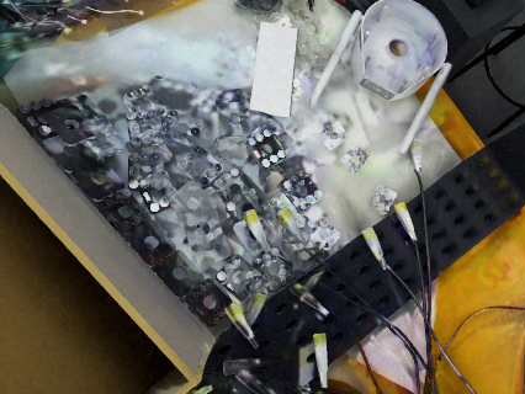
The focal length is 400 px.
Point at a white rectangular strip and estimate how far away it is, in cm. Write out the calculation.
Pixel: (272, 67)
Opposite edges: (255, 67), (294, 72)
Apparent size = sqrt((294 - 255)**2 + (72 - 67)**2) = 39 px
Actual size ~ 5.2 cm
Depth = focal length * actual size / apparent size = 400 * 5.2 / 39 = 53.3 cm
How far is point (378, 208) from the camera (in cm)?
52.1
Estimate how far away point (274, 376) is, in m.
0.427
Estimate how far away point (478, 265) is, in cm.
53.7
